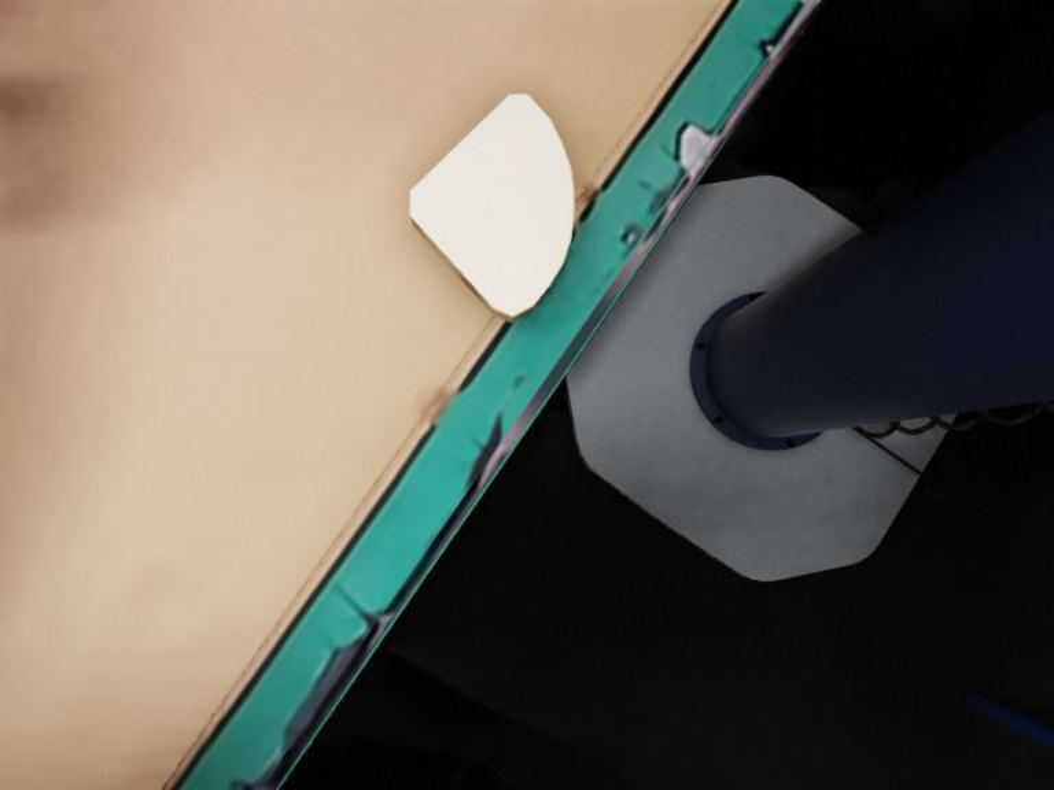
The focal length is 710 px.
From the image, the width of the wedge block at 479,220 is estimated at 4.7 centimetres.
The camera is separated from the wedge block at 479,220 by 20.1 centimetres.
